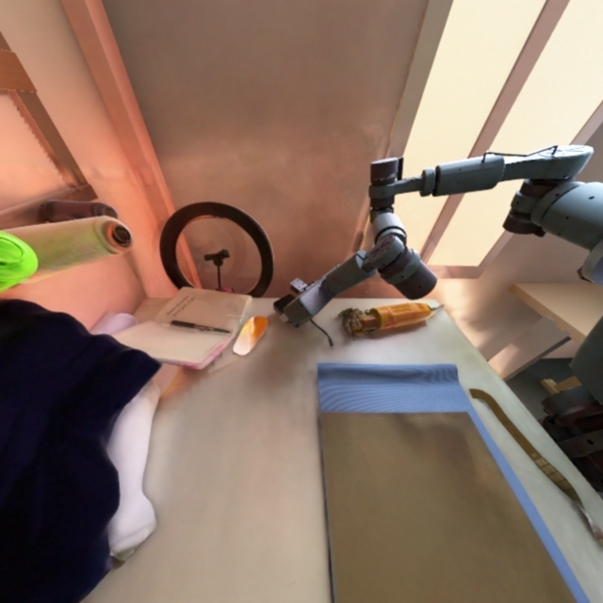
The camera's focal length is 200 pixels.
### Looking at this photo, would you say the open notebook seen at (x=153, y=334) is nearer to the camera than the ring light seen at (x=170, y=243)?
yep

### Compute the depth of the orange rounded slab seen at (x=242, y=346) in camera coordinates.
approx. 46.7 cm

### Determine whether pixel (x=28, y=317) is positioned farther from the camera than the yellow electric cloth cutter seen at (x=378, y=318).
nope

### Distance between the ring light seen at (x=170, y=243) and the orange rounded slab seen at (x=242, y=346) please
approx. 34.7 cm

